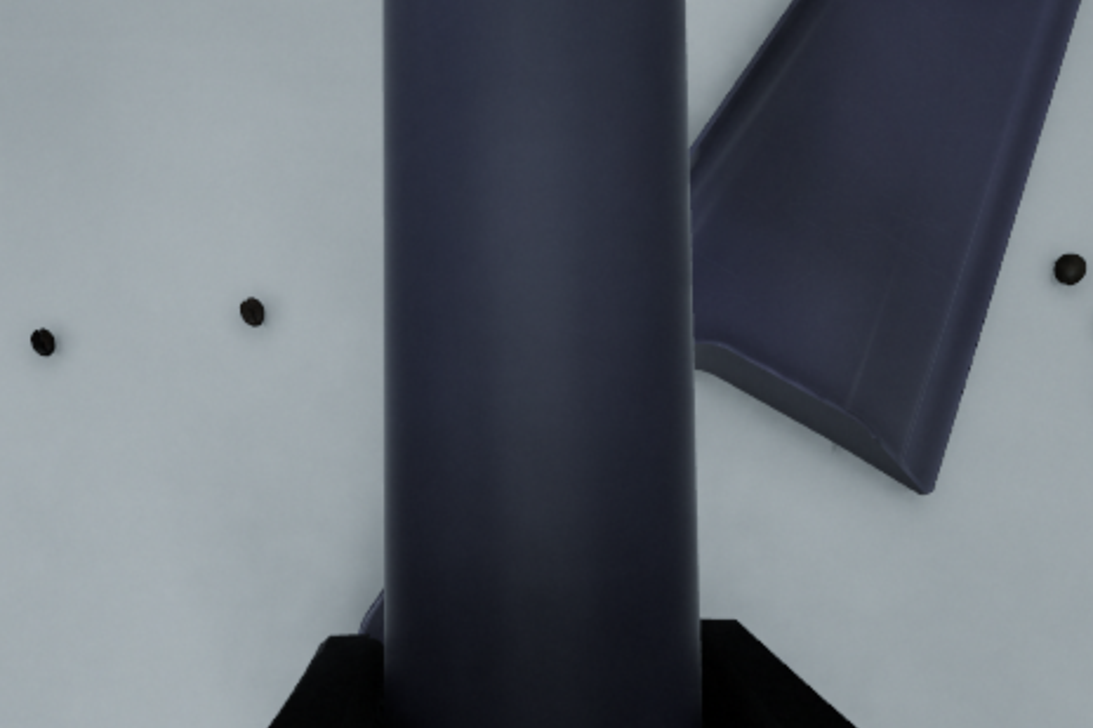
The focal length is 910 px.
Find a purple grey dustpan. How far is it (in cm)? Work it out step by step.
Location: (884, 281)
Opposite edges: (711, 116), (1017, 208)
Size in pixels = √((1017 - 711)² + (208 - 116)²) = 320 px
True size ≈ 10.9 cm
Distance = focal length × true size / size in pixels = 910 × 10.9 / 320 = 31.0 cm
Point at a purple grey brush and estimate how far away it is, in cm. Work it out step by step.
Location: (500, 512)
Opposite edges: (384, 389), (694, 388)
Size in pixels = √((694 - 384)² + (389 - 388)²) = 310 px
True size ≈ 2.7 cm
Distance = focal length × true size / size in pixels = 910 × 2.7 / 310 = 7.9 cm
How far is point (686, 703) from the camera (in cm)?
7.5
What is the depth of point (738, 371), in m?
0.287
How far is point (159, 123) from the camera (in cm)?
35.4
